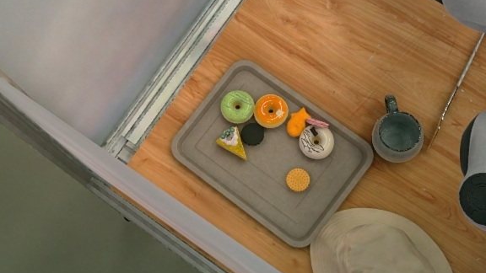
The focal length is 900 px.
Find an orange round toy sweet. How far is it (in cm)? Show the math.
Pixel: (263, 110)
Edge pixels: (259, 123), (282, 99)
Apparent size = √((282 - 259)² + (123 - 99)²) = 33 px
Real size ≈ 6.9 cm
Distance from the camera = focal length × real size / apparent size = 900 × 6.9 / 33 = 188.2 cm
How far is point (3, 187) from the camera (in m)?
2.710
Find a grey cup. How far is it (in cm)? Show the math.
Pixel: (401, 132)
Edge pixels: (389, 160), (406, 112)
Apparent size = √((406 - 389)² + (160 - 112)²) = 51 px
Real size ≈ 10.2 cm
Distance from the camera = focal length × real size / apparent size = 900 × 10.2 / 51 = 180.0 cm
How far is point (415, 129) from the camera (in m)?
1.800
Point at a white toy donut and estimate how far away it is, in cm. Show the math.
Pixel: (312, 134)
Edge pixels: (299, 137), (333, 146)
Apparent size = √((333 - 299)² + (146 - 137)²) = 35 px
Real size ≈ 6.8 cm
Distance from the camera = focal length × real size / apparent size = 900 × 6.8 / 35 = 174.9 cm
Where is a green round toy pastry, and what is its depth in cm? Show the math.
Pixel: (245, 114)
Edge pixels: (221, 106), (254, 106)
Apparent size = 254 - 221 = 33 px
Real size ≈ 6.9 cm
Distance from the camera = focal length × real size / apparent size = 900 × 6.9 / 33 = 188.2 cm
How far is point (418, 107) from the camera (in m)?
1.834
